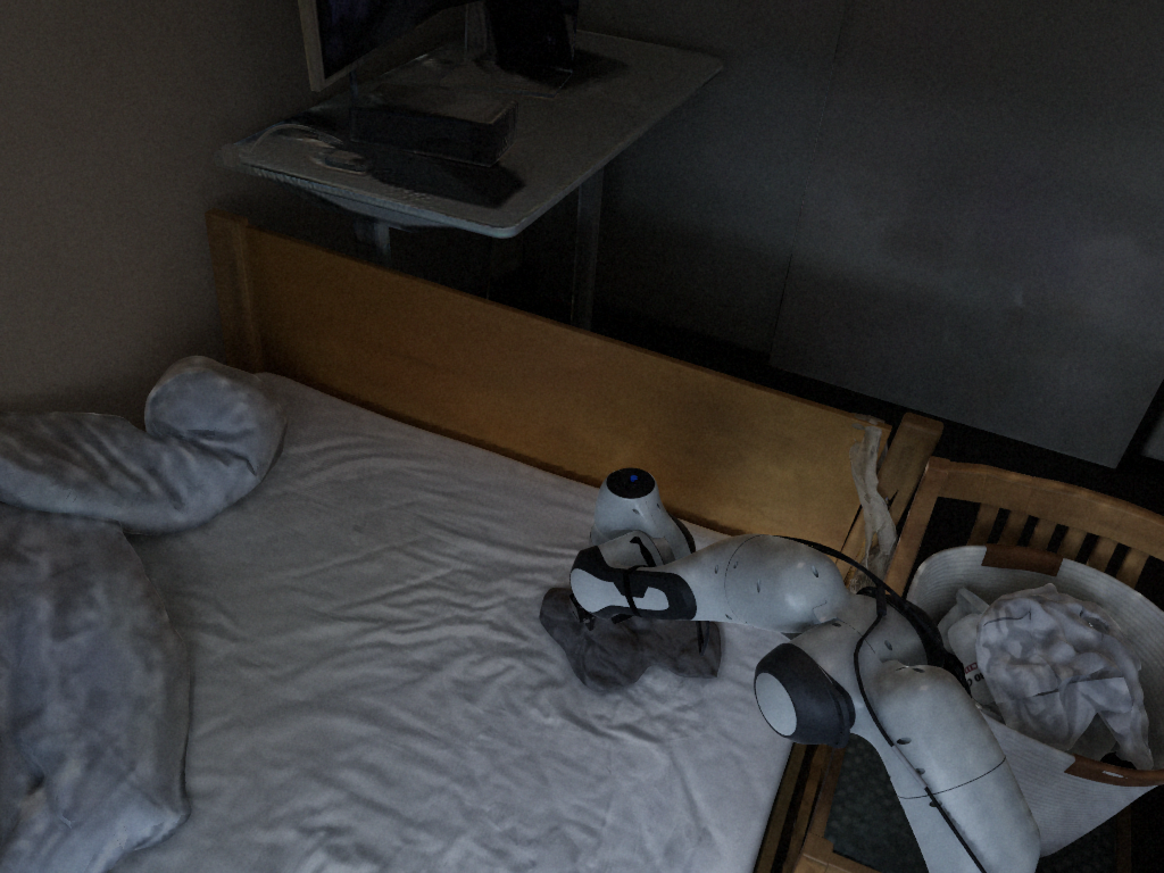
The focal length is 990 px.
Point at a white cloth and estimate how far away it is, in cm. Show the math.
Pixel: (1031, 674)
Edges: (990, 691), (1138, 670)
Size in pixels = sqrt((1138 - 990)**2 + (691 - 670)**2) = 149 px
True size ~ 21.4 cm
Depth = focal length * true size / size in pixels = 990 * 21.4 / 149 = 142.2 cm
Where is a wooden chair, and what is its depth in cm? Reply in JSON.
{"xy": [1086, 509], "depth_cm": 157.9}
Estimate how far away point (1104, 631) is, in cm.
149.4
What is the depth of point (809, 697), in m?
0.98
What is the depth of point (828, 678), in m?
0.99
